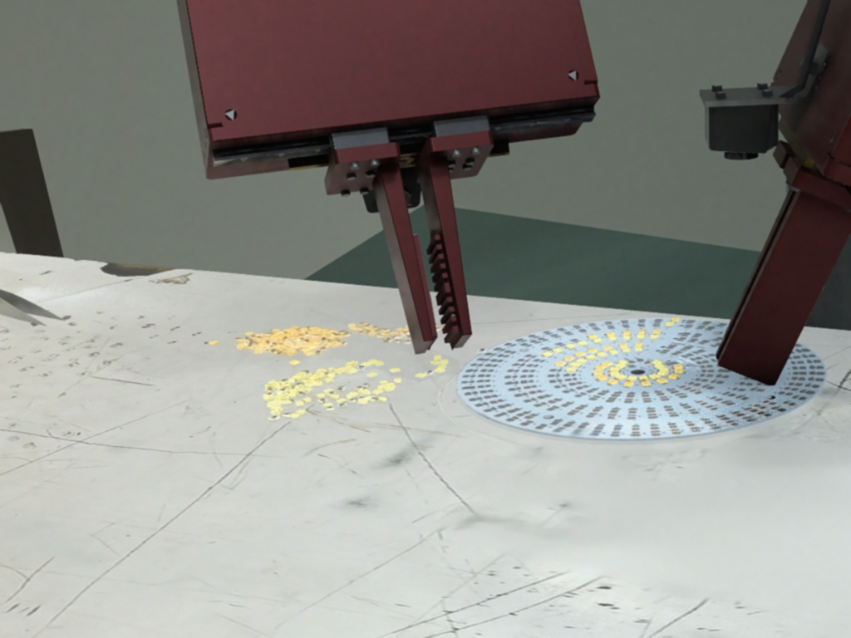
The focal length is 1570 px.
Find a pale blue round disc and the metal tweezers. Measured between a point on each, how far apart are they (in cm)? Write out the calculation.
Pale blue round disc: at (510, 388), depth ≈ 59.8 cm
Metal tweezers: at (15, 303), depth ≈ 76.5 cm
Gap across the image ≈ 23.4 cm
Depth gap = 76.5 - 59.8 = 16.7 cm
Straight-line distance = √(gap across the image² + depth gap²) = √(23.4² + 16.7²) = 28.7 cm
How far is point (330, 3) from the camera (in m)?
0.635
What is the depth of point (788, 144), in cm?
58.5
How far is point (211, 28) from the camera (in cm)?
62.4
